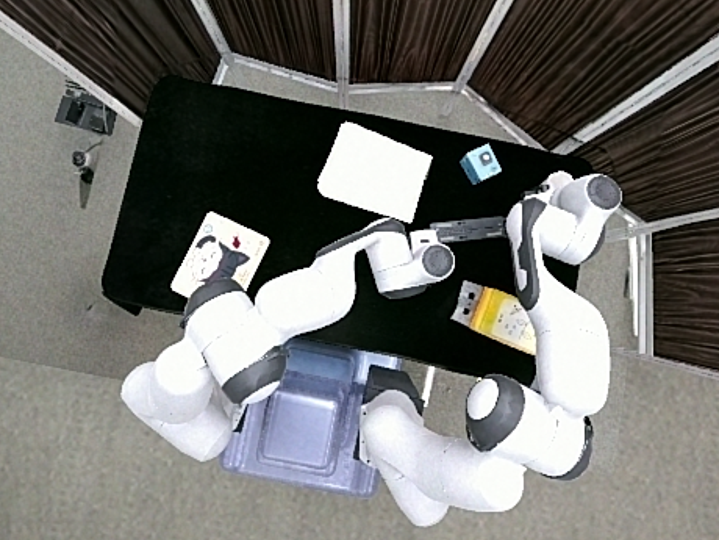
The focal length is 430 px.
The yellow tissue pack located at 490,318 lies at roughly 121 cm from the camera.
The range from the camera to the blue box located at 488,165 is 123 cm.
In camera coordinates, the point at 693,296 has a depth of 149 cm.
